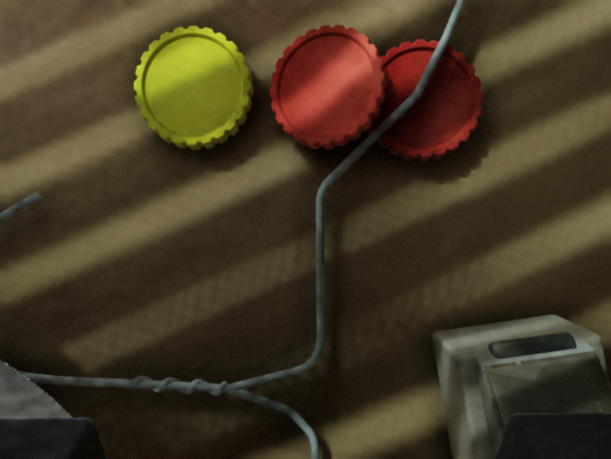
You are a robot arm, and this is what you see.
How far does the camera sit from point 248,141? I need it in inches. Reply in plain English.
I'd say 6.3 inches.
Can you measure the yellow disc at 176,85 to the bent wire at 411,100? I need it in inches. Reply in plain English.
2.6 inches
please estimate depth for the yellow disc at 176,85
I need it in inches. Reply in plain English.
I'd estimate 6.1 inches.
camera to the bent wire at 411,100 distance pls
I need it in inches. Reply in plain English.
That's 6.0 inches.
What's the depth of the red disc at 329,102 in this frame? I need it in inches. Reply in plain English.
Depth: 6.0 inches.
Please determine how far apart the red disc at 329,102 and point 456,449 are. I need it in inches. Reply in plain English.
That's roughly 3.9 inches.
